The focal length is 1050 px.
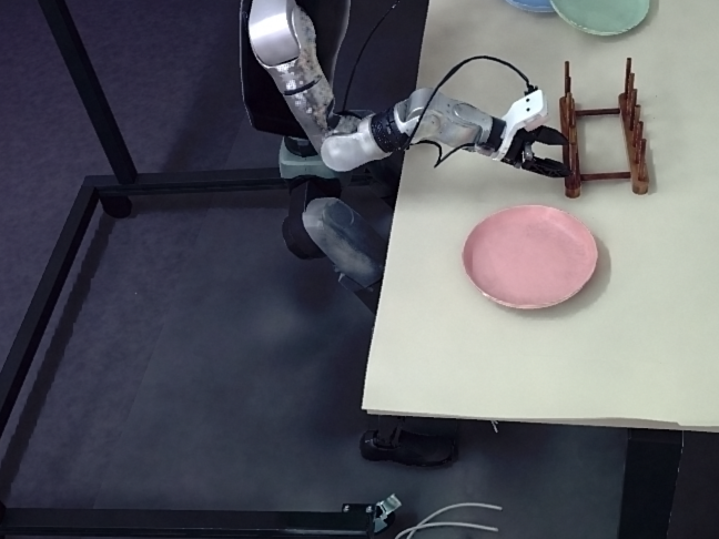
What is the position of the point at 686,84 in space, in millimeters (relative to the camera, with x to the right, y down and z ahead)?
(537, -304, 1700)

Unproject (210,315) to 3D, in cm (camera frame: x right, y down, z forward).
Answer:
(-35.8, 11.2, 255.8)

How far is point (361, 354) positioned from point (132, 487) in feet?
1.892

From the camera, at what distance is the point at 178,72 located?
321.5 cm

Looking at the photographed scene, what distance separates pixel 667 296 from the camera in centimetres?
142.0

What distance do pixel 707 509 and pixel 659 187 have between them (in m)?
0.803

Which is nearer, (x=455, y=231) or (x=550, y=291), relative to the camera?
(x=550, y=291)

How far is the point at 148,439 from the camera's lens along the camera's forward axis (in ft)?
7.692

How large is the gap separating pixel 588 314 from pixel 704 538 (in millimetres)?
820

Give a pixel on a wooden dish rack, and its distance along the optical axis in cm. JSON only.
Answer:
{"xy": [636, 144], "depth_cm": 154.7}

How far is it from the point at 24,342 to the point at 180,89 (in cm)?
104.8

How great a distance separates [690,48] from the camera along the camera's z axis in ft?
5.771

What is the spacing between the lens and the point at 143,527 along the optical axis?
6.721ft

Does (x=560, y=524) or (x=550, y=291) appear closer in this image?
(x=550, y=291)

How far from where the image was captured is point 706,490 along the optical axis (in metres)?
2.060

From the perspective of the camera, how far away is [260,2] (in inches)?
58.26

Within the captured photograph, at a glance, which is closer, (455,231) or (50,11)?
(455,231)

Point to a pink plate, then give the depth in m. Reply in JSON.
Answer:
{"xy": [497, 253], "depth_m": 1.509}

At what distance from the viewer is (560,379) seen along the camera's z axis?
135.6cm
